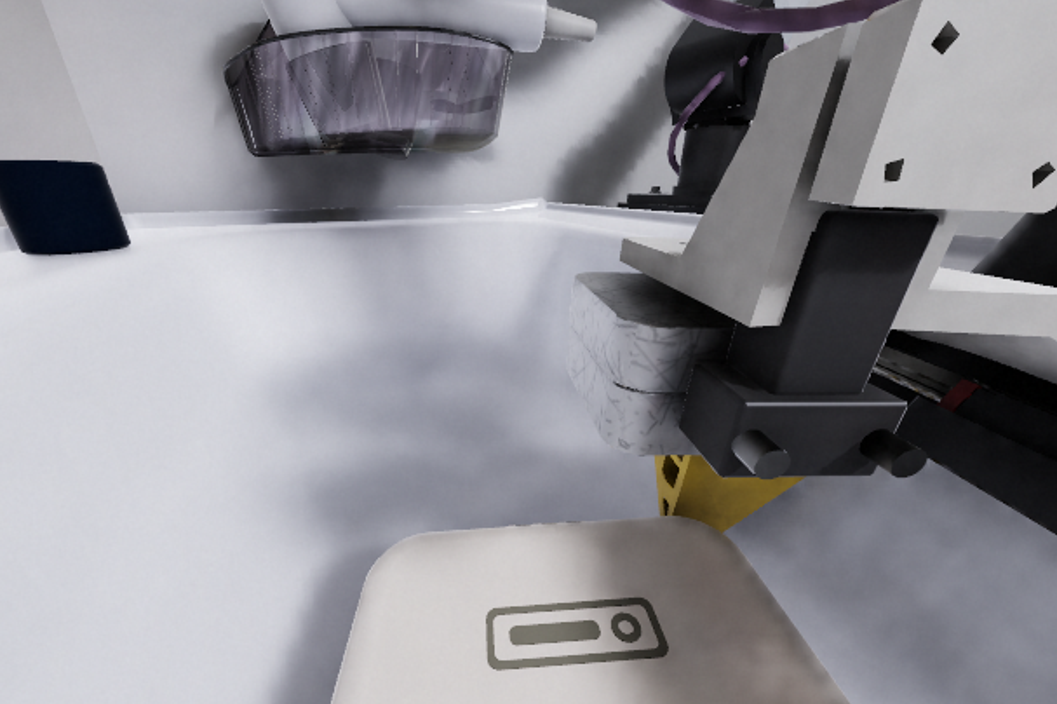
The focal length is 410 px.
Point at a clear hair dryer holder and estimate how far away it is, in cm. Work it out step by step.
Location: (323, 107)
Edge pixels: (226, 86), (504, 98)
Apparent span = √((504 - 226)² + (98 - 86)²) = 278 px
Real span ≈ 23.7 cm
Depth = focal length · real span / apparent span = 410 · 23.7 / 278 = 35.0 cm
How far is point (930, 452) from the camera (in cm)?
7.3
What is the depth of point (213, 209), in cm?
44.5
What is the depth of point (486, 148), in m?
0.500
